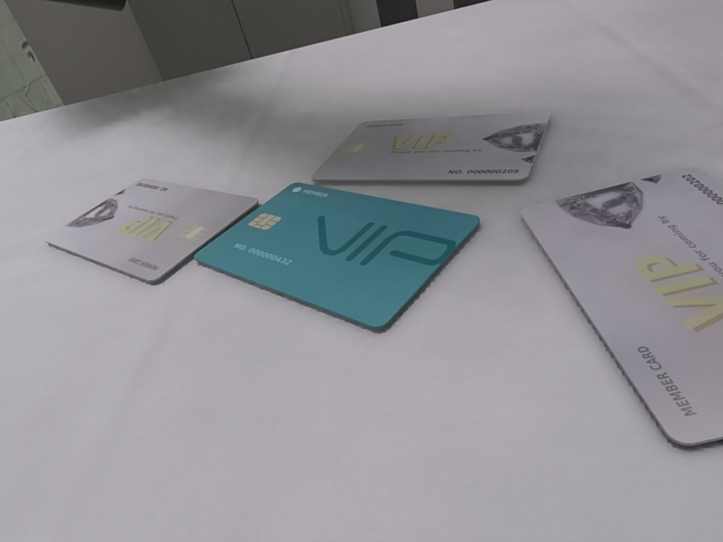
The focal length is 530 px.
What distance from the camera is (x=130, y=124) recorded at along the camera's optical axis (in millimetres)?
352

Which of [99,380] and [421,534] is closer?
[421,534]

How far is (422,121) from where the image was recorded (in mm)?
236

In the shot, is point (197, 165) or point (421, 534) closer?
point (421, 534)

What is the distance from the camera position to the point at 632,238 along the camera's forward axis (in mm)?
141

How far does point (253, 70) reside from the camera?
15.40 inches

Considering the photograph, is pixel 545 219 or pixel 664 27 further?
pixel 664 27

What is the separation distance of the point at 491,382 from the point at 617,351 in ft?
0.090

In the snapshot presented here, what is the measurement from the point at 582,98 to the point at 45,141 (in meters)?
0.345

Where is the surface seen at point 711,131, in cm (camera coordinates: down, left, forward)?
(-4.7, -11.7, 17.8)

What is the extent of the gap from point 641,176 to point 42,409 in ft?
0.621

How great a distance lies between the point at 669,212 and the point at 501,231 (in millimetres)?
45

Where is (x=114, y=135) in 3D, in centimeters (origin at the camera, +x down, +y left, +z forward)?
(-8.7, 15.9, 34.0)

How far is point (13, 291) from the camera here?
0.670 ft

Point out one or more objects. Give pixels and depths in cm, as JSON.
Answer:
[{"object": "teal card", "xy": [306, 243], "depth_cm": 17.7}, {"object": "silver card", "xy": [375, 145], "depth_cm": 22.7}]

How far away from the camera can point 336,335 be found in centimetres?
14.1

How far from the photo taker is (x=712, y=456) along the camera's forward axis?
94mm

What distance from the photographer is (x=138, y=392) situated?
0.142 metres
